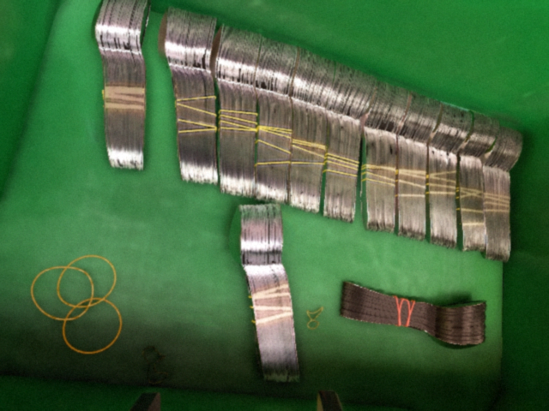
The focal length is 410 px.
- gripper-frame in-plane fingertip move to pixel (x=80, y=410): To line the gripper up with pixel (x=80, y=410) in its own frame, it should move 5 inches left and 3 inches down.
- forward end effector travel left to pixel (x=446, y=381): 13 inches.
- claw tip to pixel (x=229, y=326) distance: 11 inches.
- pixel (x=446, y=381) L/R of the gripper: Right.
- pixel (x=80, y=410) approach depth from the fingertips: 6 inches.
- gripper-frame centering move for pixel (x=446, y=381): The gripper should go 9 inches right and 5 inches down.
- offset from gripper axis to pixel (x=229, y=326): Left by 1 inch / down by 2 inches.
